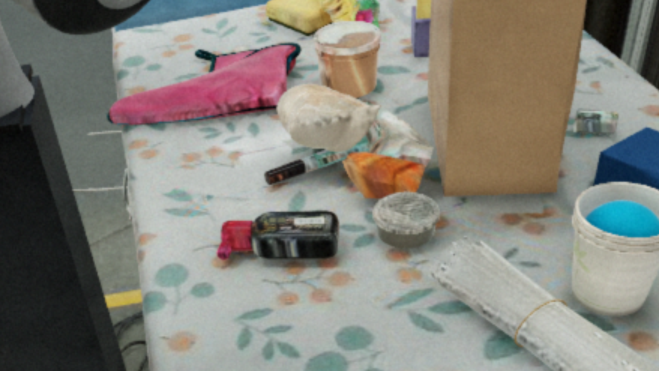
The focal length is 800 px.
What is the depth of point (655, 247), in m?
0.58
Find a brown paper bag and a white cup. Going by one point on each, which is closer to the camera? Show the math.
Brown paper bag: pixel (482, 87), depth ≈ 71.3 cm
White cup: pixel (616, 284), depth ≈ 61.3 cm
Compare the depths: 61.3 < 71.3
Closer to the camera: white cup
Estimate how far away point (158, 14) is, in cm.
122.2
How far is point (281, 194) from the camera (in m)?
0.82
